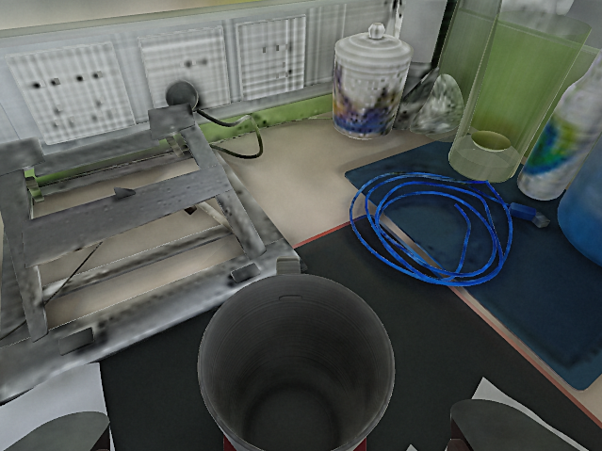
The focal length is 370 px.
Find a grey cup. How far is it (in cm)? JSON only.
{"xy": [271, 387], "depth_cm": 24.3}
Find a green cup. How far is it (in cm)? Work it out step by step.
Location: (520, 59)
Edges: (476, 73), (547, 111)
Apparent size = sqrt((547 - 476)^2 + (111 - 73)^2) = 81 px
True size: about 7.9 cm
Depth = focal length * true size / apparent size = 370 * 7.9 / 81 = 36.1 cm
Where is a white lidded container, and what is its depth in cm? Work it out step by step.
Location: (363, 94)
Edges: (366, 139), (372, 64)
Apparent size = sqrt((372 - 366)^2 + (139 - 64)^2) = 75 px
True size: about 9.8 cm
Depth = focal length * true size / apparent size = 370 * 9.8 / 75 = 48.3 cm
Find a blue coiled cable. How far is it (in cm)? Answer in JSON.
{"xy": [514, 211], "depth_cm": 37.9}
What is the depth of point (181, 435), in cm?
22.8
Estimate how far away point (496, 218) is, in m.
0.382
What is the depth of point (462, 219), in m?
0.380
